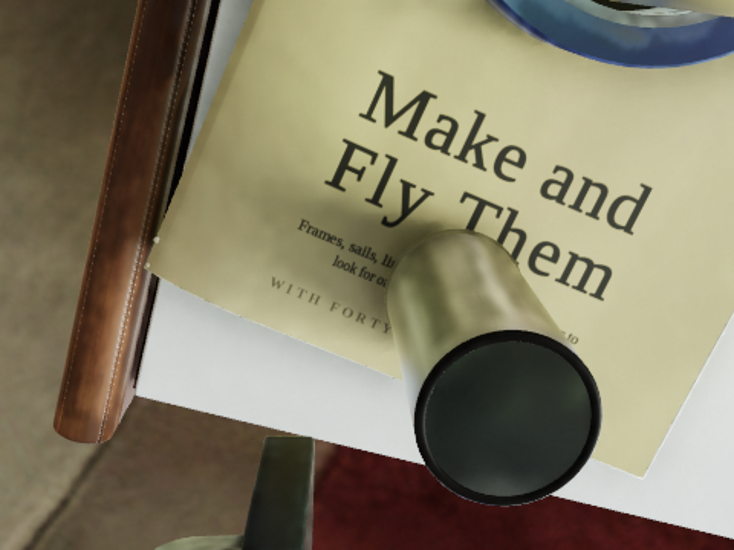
the cylinder at [482, 431] z distance from camera: 19.1 centimeters.
the surface at [34, 428] z distance from camera: 73.5 centimeters.
farther target (the surface at [412, 378], the surface at [678, 71]): The surface at [678, 71].
the surface at [483, 423] z-depth: 19.1 centimeters.
foreground pick, the surface at [650, 427] vs the surface at [441, 304]: The surface at [441, 304].
